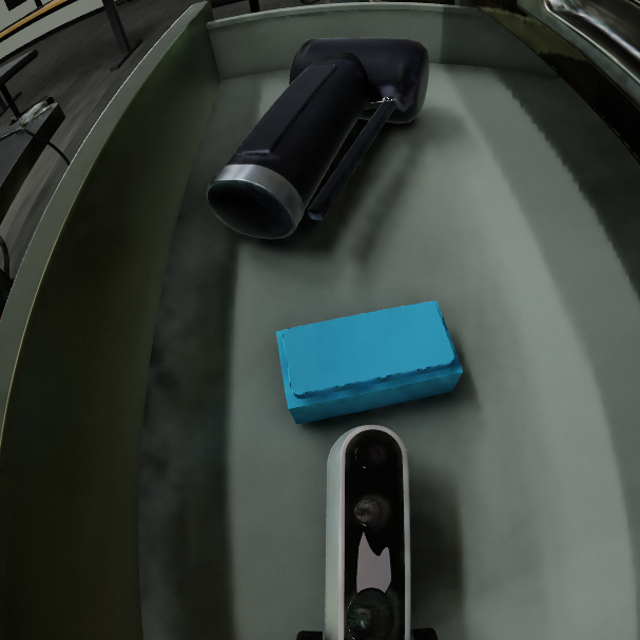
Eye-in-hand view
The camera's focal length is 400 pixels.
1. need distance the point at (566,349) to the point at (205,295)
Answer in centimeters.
~17.2 cm
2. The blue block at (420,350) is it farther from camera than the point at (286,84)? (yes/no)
no
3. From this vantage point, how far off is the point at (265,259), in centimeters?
~19.7 cm
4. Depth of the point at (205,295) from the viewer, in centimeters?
~18.9 cm
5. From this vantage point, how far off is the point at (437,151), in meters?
~0.235 m
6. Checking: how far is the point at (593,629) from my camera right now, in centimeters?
~9.3 cm
